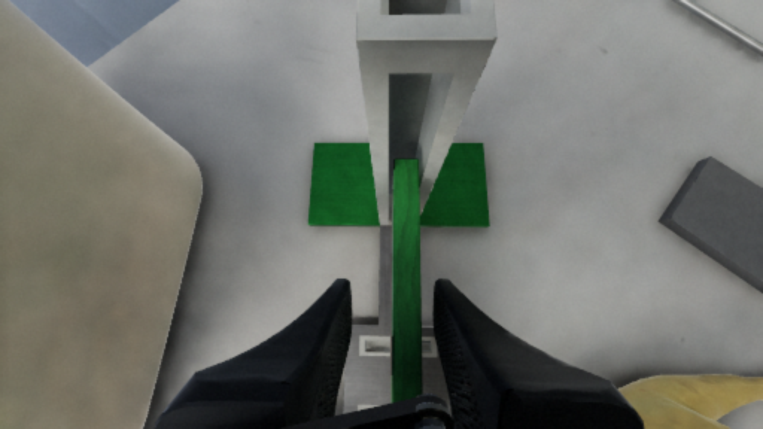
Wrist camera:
Estimate the left/right move needed to align the gripper with the dark grey board at (711,204).
(A) left 22.4 cm (B) right 22.4 cm
=> (B)
Should the end effector go left or right so it's aligned with the surface at (264,127)?
(A) left (B) right
=> (A)
My fingers vs the surface at (760,167): how far apart, left to right?
(A) left 28.0 cm (B) right 28.0 cm
=> (B)
fingers to the surface at (747,414) how far
(A) 17.6 cm (B) 24.9 cm (C) 35.4 cm (D) 12.4 cm
=> (B)
What forward advance puts the fingertips level with the dark grey board at (711,204)?
(A) 9.9 cm (B) 2.3 cm (C) 3.7 cm (D) 6.1 cm
=> (A)
How much more forward travel do the fingers need to be level with the surface at (760,167)?
(A) 26.9 cm (B) 57.4 cm (C) 12.6 cm
=> (C)
